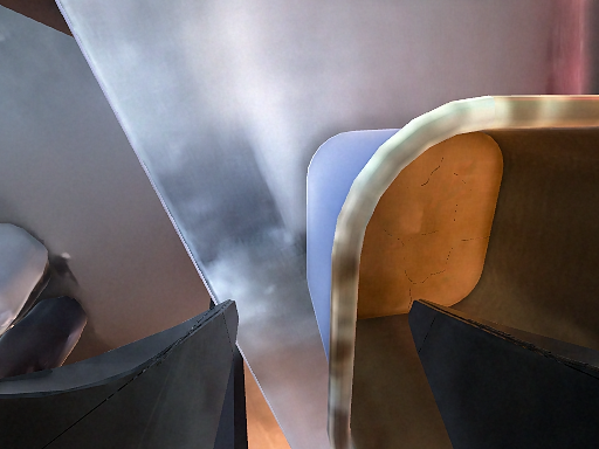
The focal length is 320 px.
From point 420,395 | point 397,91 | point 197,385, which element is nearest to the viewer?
point 197,385

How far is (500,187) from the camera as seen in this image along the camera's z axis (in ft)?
0.58

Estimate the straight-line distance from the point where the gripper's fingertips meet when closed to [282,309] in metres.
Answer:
0.10

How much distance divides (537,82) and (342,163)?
0.15 m

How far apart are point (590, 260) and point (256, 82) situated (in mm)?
169

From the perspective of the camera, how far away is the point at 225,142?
0.534 ft

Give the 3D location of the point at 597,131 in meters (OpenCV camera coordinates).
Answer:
(0.106, -0.033, 0.114)

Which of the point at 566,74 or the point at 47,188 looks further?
the point at 47,188

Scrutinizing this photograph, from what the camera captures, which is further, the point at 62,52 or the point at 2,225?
the point at 2,225

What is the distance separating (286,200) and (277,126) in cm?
4.0

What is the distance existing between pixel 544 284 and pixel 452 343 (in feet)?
0.35

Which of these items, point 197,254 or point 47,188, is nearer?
point 197,254

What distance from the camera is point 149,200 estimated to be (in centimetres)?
91.4

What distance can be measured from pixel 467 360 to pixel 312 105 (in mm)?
132

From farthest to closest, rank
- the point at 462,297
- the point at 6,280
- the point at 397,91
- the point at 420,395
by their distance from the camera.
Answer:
the point at 6,280 → the point at 462,297 → the point at 397,91 → the point at 420,395

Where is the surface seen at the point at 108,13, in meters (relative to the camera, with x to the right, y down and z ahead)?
(-0.081, -0.089, 0.136)

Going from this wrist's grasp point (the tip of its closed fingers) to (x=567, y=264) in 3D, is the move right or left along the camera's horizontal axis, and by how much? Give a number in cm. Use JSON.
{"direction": "right", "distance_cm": 11.4}

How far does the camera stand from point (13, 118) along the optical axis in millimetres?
786

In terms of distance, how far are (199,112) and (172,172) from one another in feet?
0.11

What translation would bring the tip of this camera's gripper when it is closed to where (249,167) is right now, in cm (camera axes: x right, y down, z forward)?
(-3.5, -5.5, 5.5)

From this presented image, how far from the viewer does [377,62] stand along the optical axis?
0.16m

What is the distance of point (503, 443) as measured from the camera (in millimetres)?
68

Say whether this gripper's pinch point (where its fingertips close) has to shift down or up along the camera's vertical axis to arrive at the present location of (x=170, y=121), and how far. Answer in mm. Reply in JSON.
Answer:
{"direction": "up", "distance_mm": 75}

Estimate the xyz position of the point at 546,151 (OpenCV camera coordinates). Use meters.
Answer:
(0.112, -0.033, 0.145)

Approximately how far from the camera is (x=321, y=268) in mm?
135

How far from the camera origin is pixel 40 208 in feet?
2.84

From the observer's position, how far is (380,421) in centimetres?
13.2
